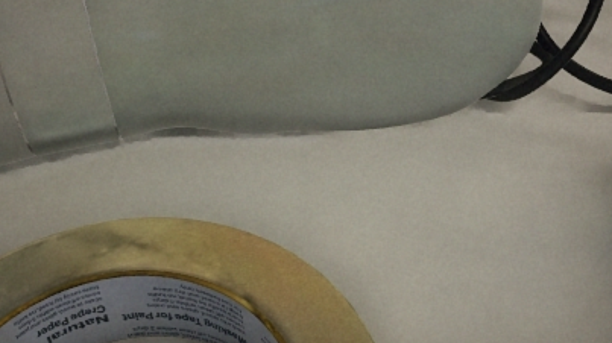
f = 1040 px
* **sensor-to-beige tape roll at 283,304 distance:** 23.8 centimeters.
* **sensor-to-pixel 182,67 distance:** 28.4 centimeters.
* **pixel 486,179 distance to camera:** 29.6 centimeters.
* **pixel 176,96 z-depth:** 29.2 centimeters.
* **est. distance the beige tape roll at 283,304 to pixel 31,72:** 9.6 centimeters.
* **pixel 176,96 / pixel 295,217 distance:** 4.8 centimeters.
* **lens-to-pixel 149,239 distance:** 25.5 centimeters.
* **pixel 350,217 distance from lens:** 28.8 centimeters.
